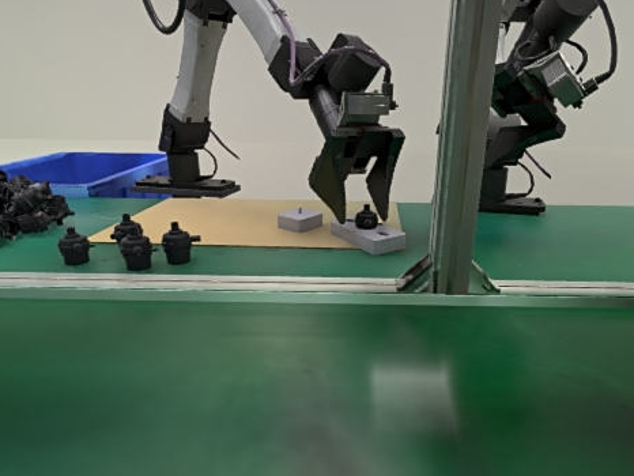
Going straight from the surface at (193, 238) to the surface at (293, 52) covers 30.6 centimetres.
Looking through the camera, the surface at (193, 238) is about 60.2 centimetres away.
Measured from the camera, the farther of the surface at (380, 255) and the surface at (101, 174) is the surface at (101, 174).
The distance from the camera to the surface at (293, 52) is 69.1 centimetres.
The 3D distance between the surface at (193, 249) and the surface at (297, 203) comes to 28.2 centimetres.
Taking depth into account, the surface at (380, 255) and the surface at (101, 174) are 109.7 centimetres apart.
